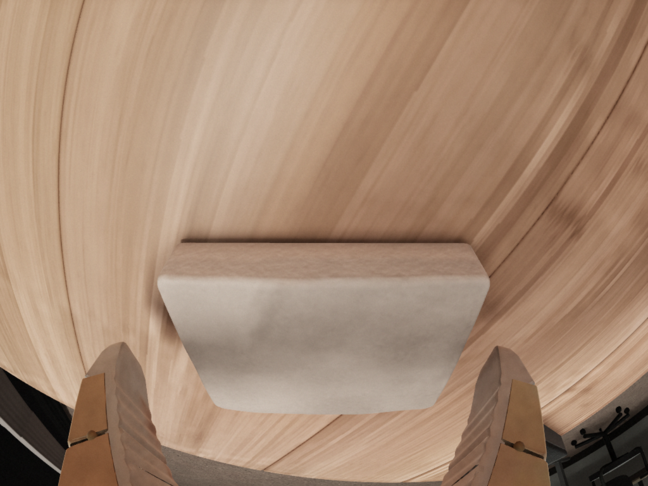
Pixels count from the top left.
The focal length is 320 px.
How much farther into the scene does pixel x=625, y=345 lie than the cream square block near x=245, y=316?
A. 3 centimetres
B. 11 centimetres
C. 6 centimetres
-> C. 6 centimetres
Depth check: is pixel x=433, y=398 in front of pixel x=502, y=173 from the camera's point of view?
A. Yes
B. No
-> B. No
Find the depth of pixel x=219, y=454.
A. 22 centimetres
B. 31 centimetres
-> A. 22 centimetres
